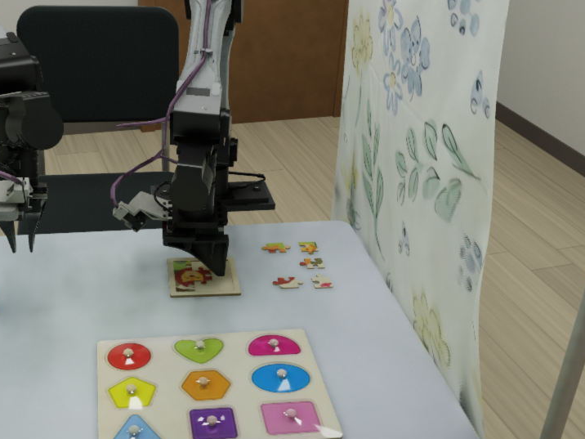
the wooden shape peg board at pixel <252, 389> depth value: 4 ft
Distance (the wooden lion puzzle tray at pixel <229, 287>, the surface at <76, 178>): 3 ft
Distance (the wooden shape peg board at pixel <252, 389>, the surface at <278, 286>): 1 ft
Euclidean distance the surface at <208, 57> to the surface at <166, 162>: 4 ft
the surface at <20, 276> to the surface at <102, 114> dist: 3 ft
